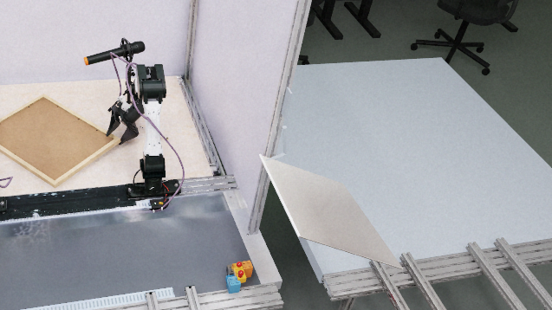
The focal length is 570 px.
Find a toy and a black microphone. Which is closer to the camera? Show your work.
Toy: pixel (239, 271), depth ~ 176.5 cm
Black microphone: pixel (106, 57), depth ~ 224.4 cm
Compare the depths: 176.5 < 224.4
Closer to the camera: toy
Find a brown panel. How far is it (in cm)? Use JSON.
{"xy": [26, 131], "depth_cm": 224.6}
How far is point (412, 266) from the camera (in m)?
1.920
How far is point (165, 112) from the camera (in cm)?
246.1
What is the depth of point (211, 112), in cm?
244.2
